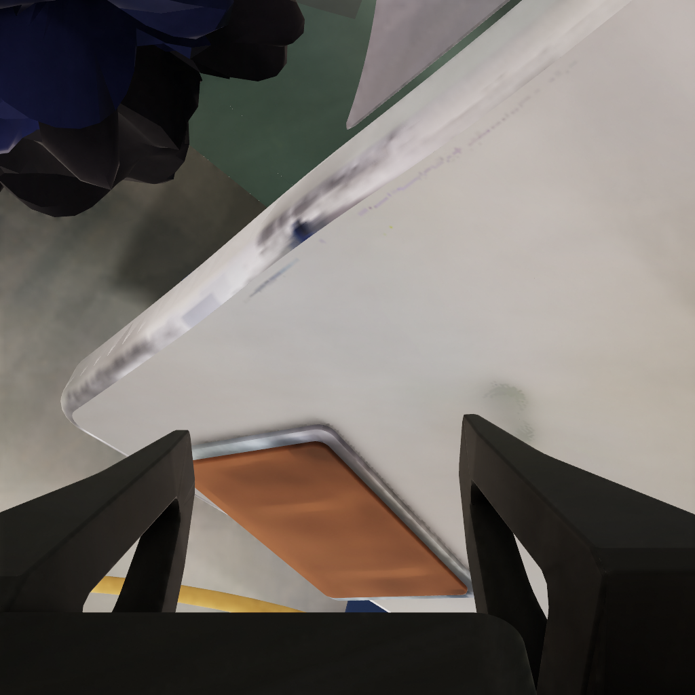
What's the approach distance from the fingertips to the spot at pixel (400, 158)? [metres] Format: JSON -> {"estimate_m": 0.220}
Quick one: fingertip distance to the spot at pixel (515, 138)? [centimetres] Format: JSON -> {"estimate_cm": 21.4}
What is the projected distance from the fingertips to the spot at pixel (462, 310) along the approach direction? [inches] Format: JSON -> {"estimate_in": 9.7}
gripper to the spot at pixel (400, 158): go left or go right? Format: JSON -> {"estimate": "right"}
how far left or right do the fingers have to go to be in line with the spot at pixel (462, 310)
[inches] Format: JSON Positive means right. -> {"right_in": 2.5}
